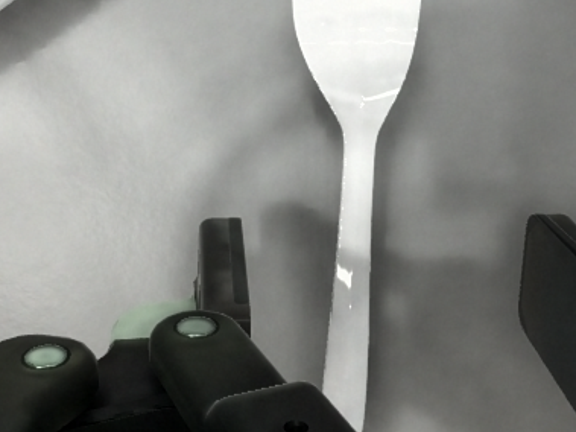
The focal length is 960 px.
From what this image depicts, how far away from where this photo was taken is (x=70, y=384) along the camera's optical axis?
4.34 inches

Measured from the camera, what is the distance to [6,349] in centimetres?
11.6

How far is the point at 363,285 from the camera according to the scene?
0.620 feet

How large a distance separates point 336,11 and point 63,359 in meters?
0.09

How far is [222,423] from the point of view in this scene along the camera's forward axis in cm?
9.7

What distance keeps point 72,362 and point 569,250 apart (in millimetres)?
80

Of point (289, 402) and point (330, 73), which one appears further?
point (330, 73)

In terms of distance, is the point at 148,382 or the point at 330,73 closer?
the point at 148,382

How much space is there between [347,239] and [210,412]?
87 mm

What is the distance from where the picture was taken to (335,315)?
7.54 inches

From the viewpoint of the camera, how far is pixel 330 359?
19.6cm

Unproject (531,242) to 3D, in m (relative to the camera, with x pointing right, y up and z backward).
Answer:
(0.042, -0.005, -0.168)

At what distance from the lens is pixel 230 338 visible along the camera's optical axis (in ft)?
0.39

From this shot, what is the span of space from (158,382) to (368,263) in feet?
0.24

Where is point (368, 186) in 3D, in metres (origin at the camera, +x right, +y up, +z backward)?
(0.015, 0.006, -0.179)

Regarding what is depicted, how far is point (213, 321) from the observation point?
0.401 feet

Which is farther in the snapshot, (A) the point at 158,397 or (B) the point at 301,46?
(B) the point at 301,46
